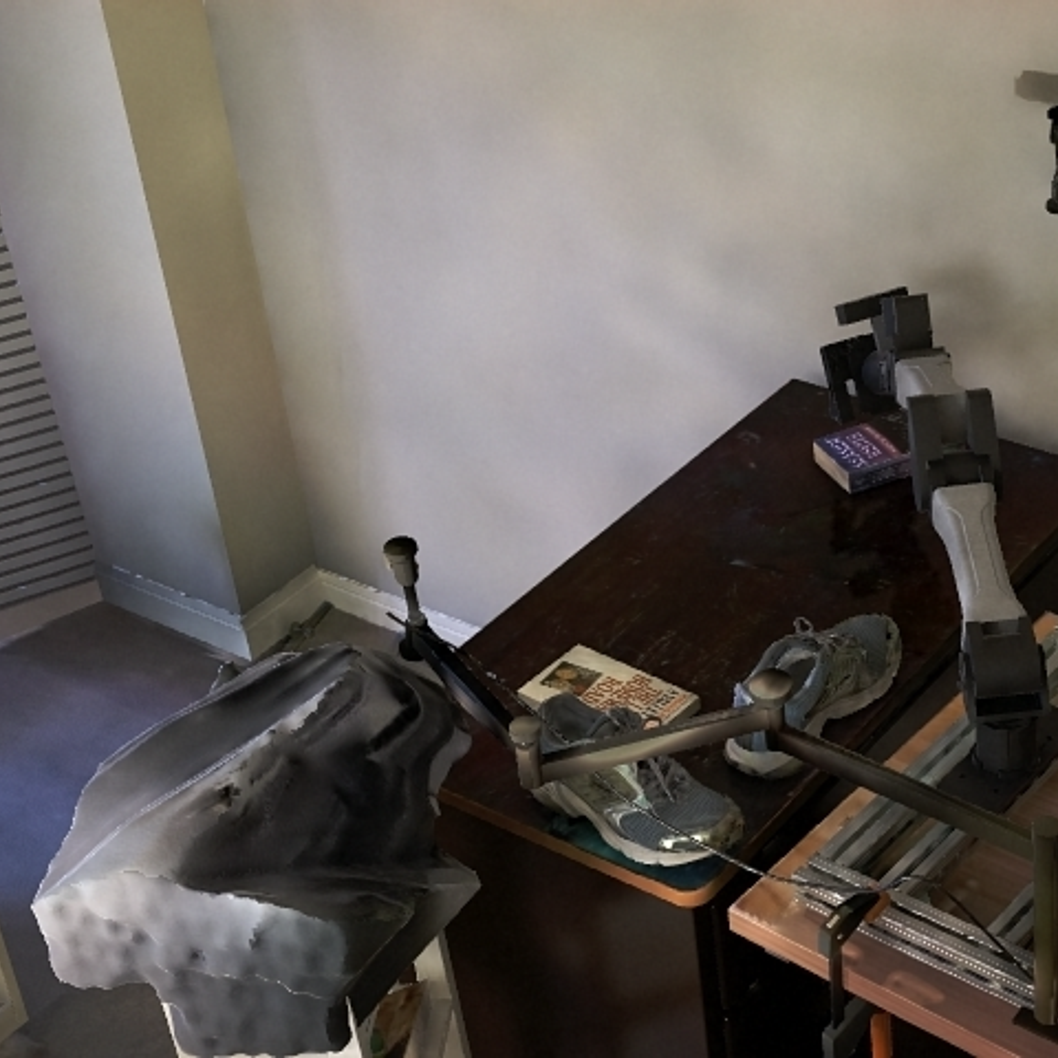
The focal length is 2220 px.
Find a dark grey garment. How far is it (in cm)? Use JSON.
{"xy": [322, 761], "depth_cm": 203.3}
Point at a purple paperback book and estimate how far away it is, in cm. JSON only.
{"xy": [869, 450], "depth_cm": 281.5}
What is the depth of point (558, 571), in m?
2.70
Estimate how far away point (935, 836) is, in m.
2.21
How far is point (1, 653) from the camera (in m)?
4.01
